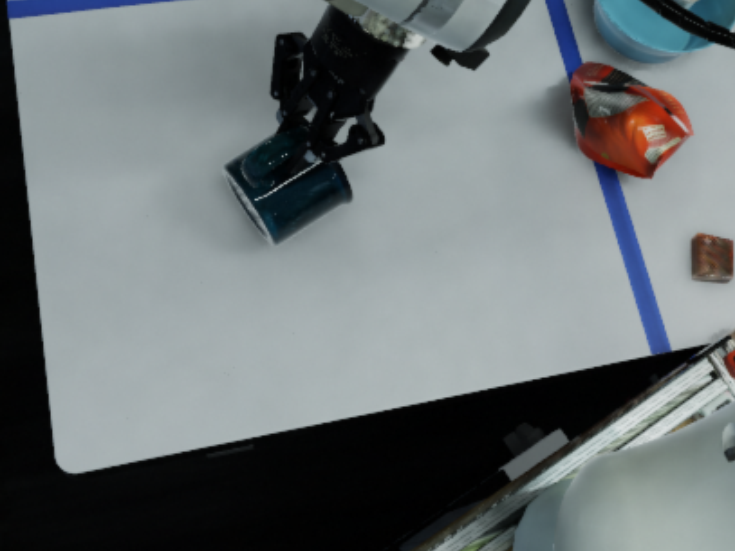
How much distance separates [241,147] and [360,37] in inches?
11.49

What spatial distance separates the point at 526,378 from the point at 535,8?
17.77 inches

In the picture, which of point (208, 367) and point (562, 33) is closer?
point (208, 367)

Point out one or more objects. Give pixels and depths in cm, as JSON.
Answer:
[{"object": "red snack bag", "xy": [611, 112], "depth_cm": 91.1}, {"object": "small brown packet", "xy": [714, 257], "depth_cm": 92.1}, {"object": "dark teal mug", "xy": [260, 168], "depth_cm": 78.1}]

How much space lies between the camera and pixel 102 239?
88.4 cm

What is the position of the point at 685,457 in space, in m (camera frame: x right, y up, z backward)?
(0.143, -0.082, -0.378)

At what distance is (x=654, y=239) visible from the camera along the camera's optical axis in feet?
3.077

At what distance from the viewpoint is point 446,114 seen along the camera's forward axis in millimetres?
964

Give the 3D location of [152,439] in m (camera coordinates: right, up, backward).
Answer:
(-0.204, -0.156, -0.826)

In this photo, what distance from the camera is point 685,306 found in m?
0.916

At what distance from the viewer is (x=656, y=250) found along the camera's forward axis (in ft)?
3.064

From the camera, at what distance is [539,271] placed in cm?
91.4

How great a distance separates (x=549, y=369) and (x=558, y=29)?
41.4 centimetres

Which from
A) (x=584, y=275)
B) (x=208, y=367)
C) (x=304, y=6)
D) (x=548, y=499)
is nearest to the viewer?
(x=548, y=499)

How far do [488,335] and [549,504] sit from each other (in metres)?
0.220

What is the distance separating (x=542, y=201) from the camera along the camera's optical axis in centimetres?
94.1

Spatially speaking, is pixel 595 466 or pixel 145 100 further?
pixel 145 100

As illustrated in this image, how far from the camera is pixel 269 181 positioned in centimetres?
81.0
